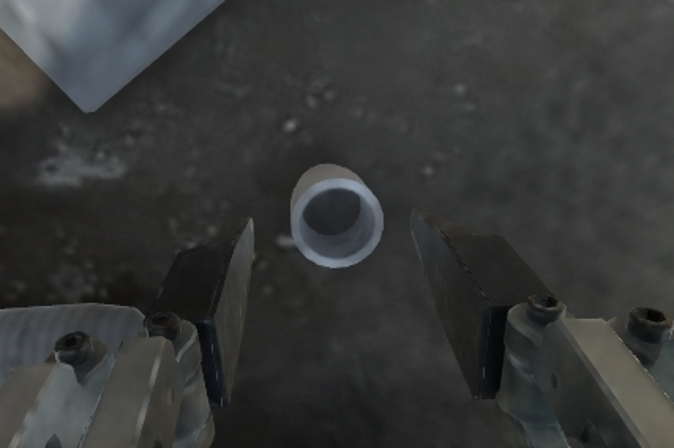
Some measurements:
In the real world, how wide is the short grey hollow cylinder? Use mm. Digits only.
27
Distance of the short grey hollow cylinder from the lens? Use mm. Digits only.
159
